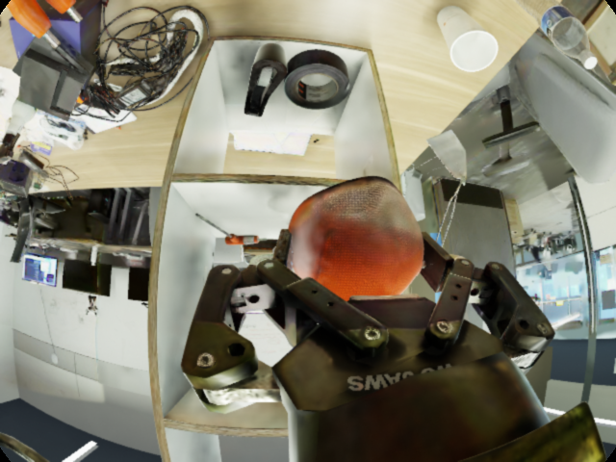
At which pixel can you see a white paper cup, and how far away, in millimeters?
(456, 27), 264 millimeters

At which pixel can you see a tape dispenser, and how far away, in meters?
(255, 104), 0.481 meters

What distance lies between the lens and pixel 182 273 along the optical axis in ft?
1.116

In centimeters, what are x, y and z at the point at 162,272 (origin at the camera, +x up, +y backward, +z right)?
(-4.9, -26.8, -17.0)

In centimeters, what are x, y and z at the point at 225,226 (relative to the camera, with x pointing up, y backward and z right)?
(0.8, -48.4, -15.9)

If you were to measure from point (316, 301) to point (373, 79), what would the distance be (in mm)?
425

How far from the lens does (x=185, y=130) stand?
315mm

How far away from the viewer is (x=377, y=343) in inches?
2.74

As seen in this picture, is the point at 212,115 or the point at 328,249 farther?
the point at 212,115

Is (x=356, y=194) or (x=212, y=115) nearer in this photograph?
(x=356, y=194)

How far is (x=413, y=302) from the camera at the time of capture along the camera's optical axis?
0.096 meters

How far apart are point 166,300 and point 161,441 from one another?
0.183m

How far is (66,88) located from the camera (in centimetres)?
27.5

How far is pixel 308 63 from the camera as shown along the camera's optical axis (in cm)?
39.1

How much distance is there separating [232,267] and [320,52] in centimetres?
45.1

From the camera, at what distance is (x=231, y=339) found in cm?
7.4

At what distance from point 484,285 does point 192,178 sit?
309 millimetres

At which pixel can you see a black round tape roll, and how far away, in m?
(334, 65), 0.397 m

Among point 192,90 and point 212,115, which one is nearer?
point 192,90

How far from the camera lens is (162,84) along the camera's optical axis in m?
0.450
